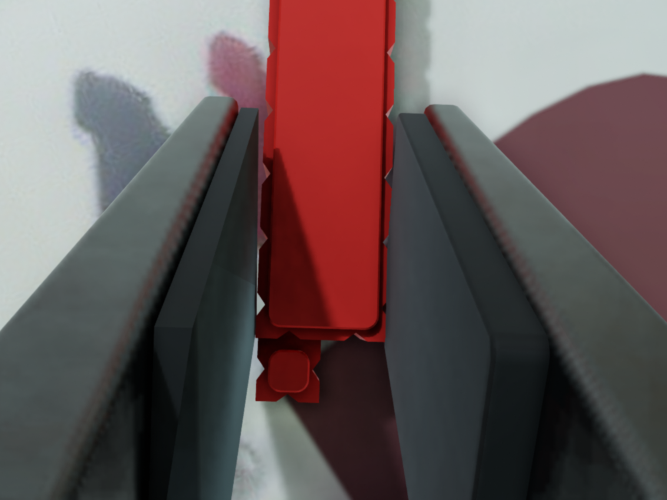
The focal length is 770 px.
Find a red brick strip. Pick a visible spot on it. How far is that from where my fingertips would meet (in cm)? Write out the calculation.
Where the fingertips would meet: at (326, 223), depth: about 9.3 cm
Red brick strip: at (314, 3), depth: about 9.6 cm
Forward = object depth - fingertip depth = 9.6 - 9.3 = 0.3 cm
Right of the fingertips: about -0.1 cm
Down from the fingertips: about -2.7 cm
Distance = sqrt(forward^2 + right^2 + down^2) = sqrt(0.3^2 + (-0.1)^2 + (-2.7)^2) = 2.7 cm
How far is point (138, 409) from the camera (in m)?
0.039
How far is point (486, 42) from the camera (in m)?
0.121
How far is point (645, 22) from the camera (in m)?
0.123
